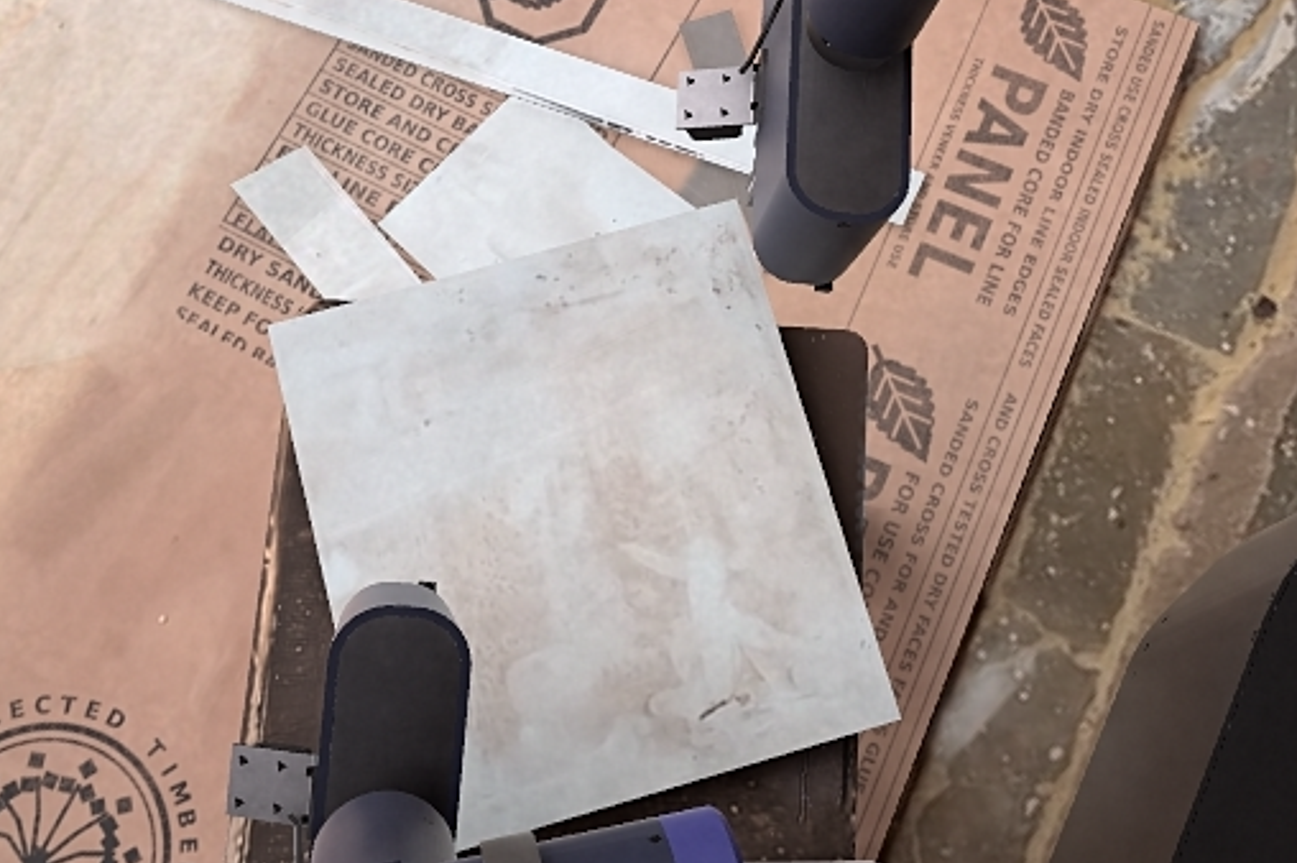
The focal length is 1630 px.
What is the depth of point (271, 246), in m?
1.342
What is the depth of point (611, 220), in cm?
134.5
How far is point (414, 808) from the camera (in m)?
0.519
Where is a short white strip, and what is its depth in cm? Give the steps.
Location: (279, 200)
Edges: (293, 260), (357, 207)
Apparent size = sqrt((357 - 293)^2 + (260 - 207)^2) = 83 px
Actual size: about 6.8 cm
Depth = focal length * actual size / apparent size = 1630 * 6.8 / 83 = 133.5 cm
